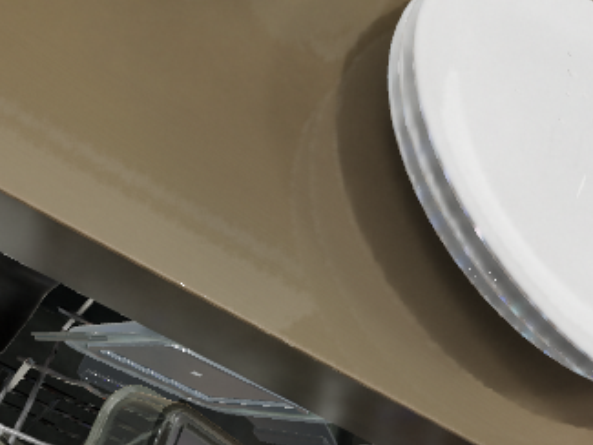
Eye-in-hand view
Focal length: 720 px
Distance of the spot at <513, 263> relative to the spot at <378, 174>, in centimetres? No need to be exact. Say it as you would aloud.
Seven centimetres.
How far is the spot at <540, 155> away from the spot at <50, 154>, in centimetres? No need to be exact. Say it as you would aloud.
Nineteen centimetres.
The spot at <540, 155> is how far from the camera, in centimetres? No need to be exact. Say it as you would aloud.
Twenty-nine centimetres.
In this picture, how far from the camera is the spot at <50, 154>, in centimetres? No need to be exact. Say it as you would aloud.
Twenty-one centimetres.
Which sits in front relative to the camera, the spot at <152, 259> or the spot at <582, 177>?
The spot at <152, 259>.
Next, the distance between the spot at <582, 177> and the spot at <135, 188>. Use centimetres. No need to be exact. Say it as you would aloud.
Eighteen centimetres.
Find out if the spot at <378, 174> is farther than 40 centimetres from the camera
No.
